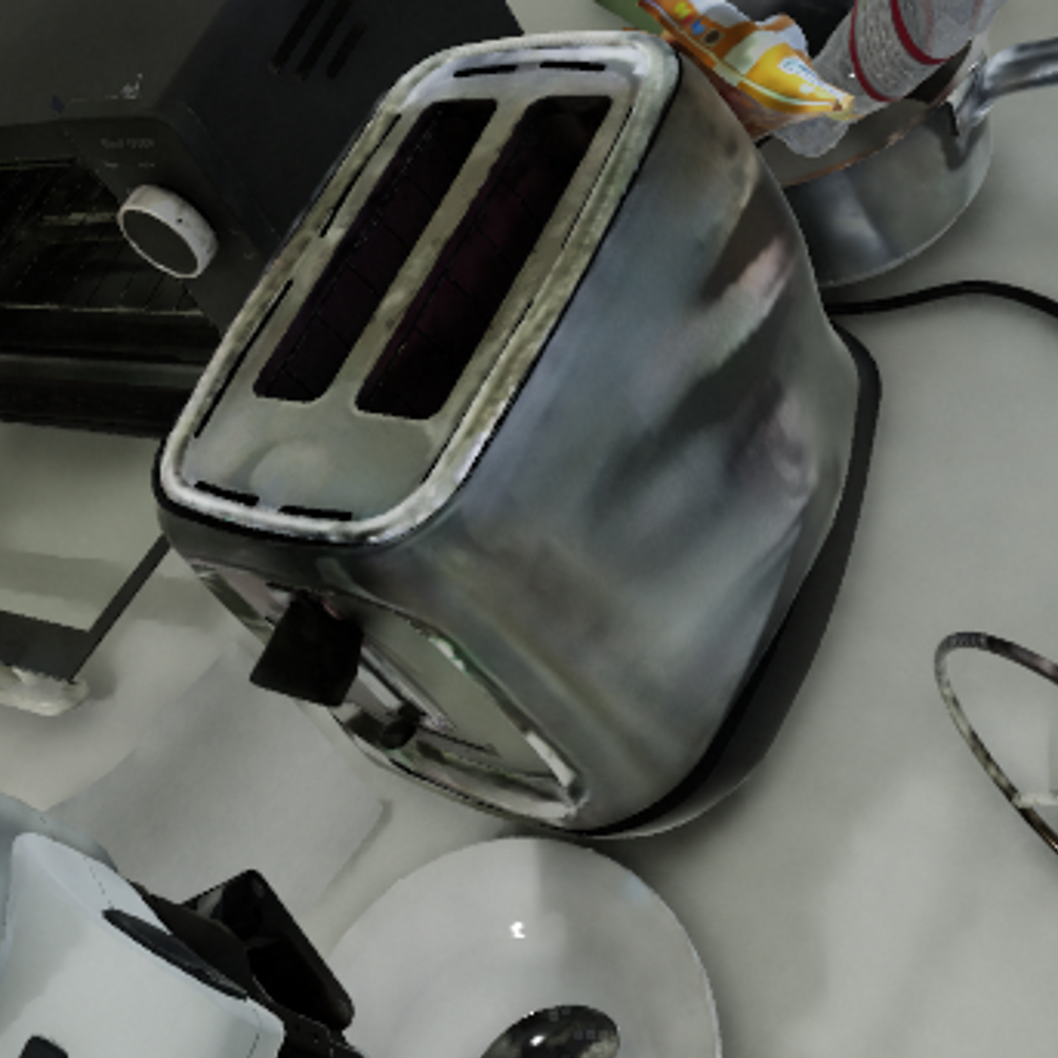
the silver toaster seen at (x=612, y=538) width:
24.3 centimeters
